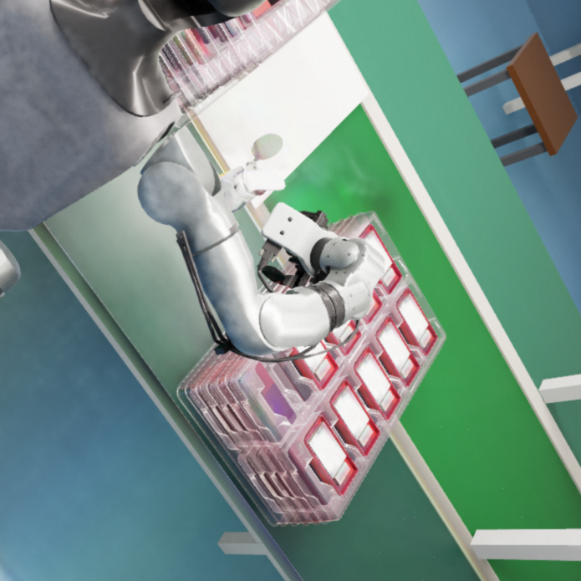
Q1. Where along the depth axis is the spot at pixel (404, 102), counting from the camera in metres?
A1. 1.87 m.

Q2. depth of the spot at pixel (492, 166)
Report lengths in metres.
A2. 2.10 m.

Q3. Find the depth of the spot at pixel (567, 297). Report lengths in metres.
A3. 2.25 m.

Q4. How far is it from the spot at pixel (492, 166) over to the spot at pixel (558, 381) in metres?
A4. 0.53 m.

Q5. Estimate depth: the spot at pixel (196, 240). Report lengths in metres.
A5. 0.88 m.

Q6. Can you tell if the spot at pixel (282, 169) is closer to the camera than the spot at pixel (558, 381)?
A6. Yes.

